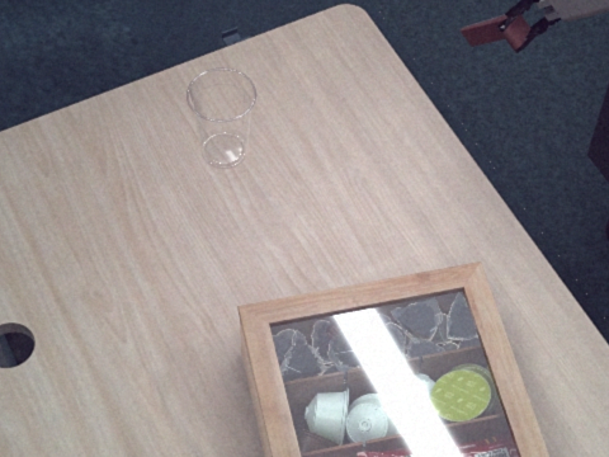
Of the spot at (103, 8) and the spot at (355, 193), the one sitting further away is the spot at (103, 8).
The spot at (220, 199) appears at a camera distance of 1.4 m.
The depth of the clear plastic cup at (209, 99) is 1.4 m.
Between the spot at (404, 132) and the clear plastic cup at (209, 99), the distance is 0.2 m.
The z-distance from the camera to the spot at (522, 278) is 1.4 m.
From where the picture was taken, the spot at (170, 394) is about 1.3 m away.
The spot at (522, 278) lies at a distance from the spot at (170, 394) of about 0.4 m.
